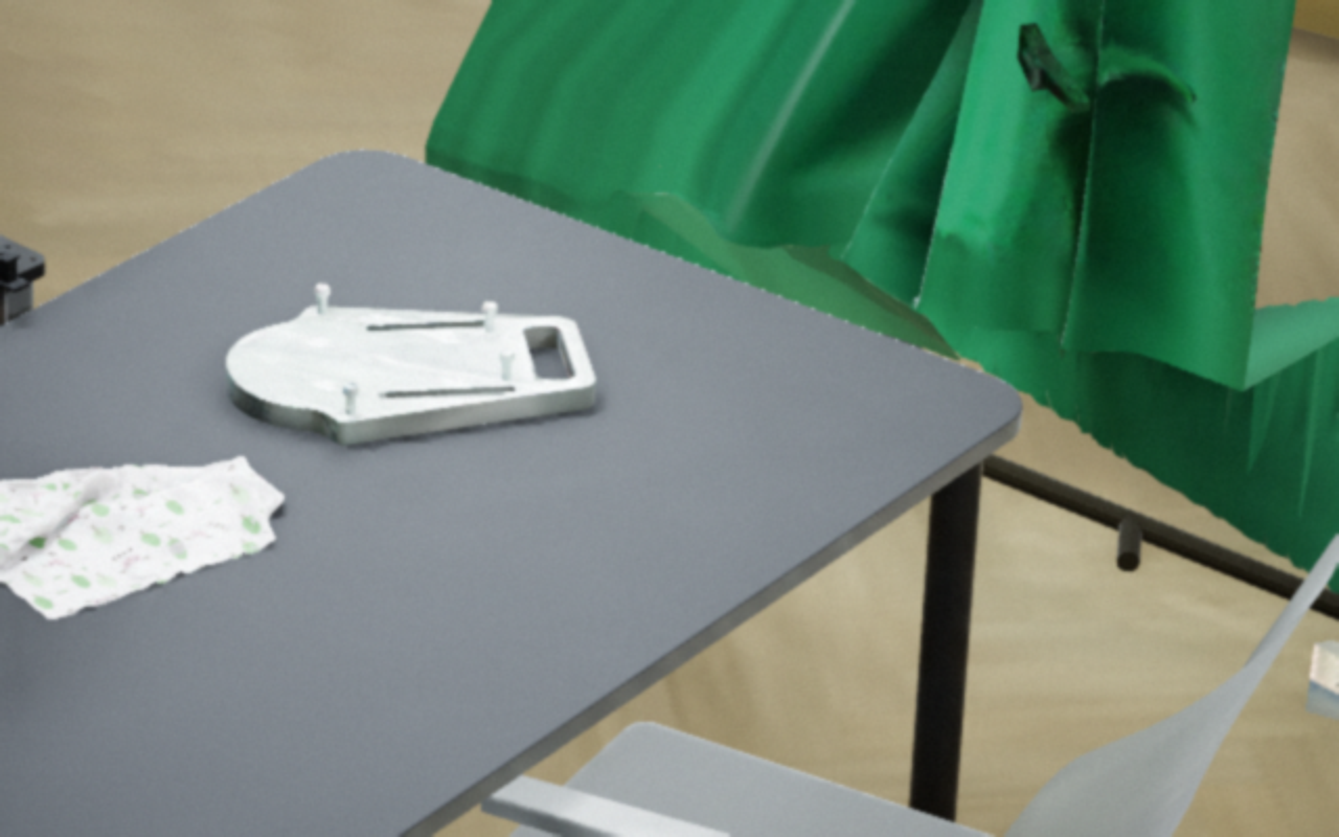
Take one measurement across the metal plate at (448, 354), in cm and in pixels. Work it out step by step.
Real size ≈ 28.5 cm
Opposite edges: (228, 354), (594, 391)
Apparent size = √((594 - 228)² + (391 - 354)²) = 368 px
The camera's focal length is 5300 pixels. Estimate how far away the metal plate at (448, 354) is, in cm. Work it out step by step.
Depth = focal length · real size / apparent size = 5300 · 28.5 / 368 = 410.5 cm
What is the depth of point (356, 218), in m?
4.36
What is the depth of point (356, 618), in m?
3.80
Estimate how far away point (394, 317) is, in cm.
416.5
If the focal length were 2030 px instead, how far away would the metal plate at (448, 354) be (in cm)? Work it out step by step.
Depth = focal length · real size / apparent size = 2030 · 28.5 / 368 = 157.2 cm
